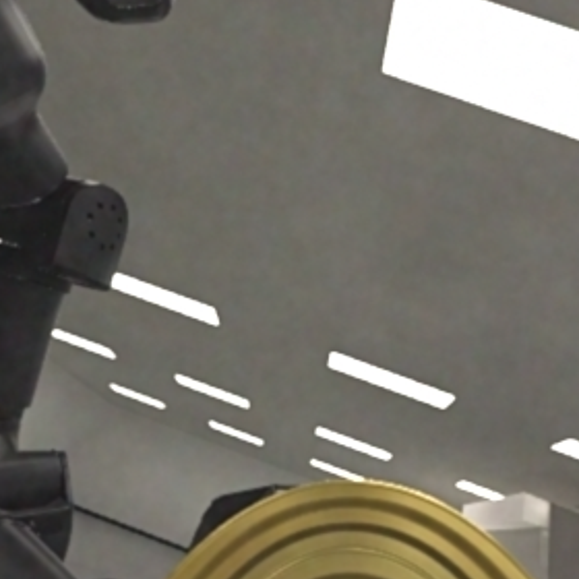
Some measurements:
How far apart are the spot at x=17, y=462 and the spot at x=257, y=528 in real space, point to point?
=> 44.3 cm
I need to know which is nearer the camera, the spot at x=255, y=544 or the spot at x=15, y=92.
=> the spot at x=255, y=544
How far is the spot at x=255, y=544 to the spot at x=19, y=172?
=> 42.7 cm
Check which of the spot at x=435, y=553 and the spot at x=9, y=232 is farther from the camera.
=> the spot at x=9, y=232
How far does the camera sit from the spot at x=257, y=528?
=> 5.6 cm
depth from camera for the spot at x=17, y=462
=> 38.0 cm
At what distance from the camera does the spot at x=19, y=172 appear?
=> 39.9 cm
